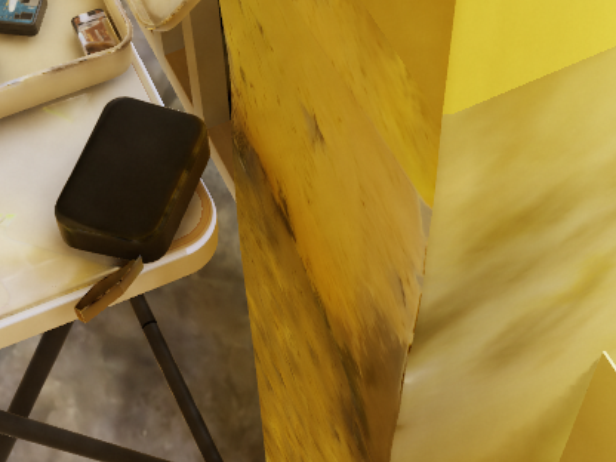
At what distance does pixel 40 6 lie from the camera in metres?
1.090

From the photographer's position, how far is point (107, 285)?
3.147 feet

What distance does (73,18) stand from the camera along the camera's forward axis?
1081mm

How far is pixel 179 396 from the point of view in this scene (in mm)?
1751

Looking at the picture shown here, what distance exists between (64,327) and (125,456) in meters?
0.275

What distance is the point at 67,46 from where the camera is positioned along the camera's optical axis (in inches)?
42.74

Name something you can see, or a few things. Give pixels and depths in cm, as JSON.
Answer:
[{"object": "black rounded box", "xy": [159, 169], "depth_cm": 98.0}]

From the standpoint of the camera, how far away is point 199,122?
100.2cm

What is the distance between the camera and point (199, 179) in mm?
1010

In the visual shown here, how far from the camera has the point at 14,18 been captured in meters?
1.083

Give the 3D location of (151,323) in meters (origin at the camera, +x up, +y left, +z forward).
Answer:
(-0.123, 0.207, 1.808)

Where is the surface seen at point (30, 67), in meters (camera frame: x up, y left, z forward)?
(0.129, 0.219, 1.075)
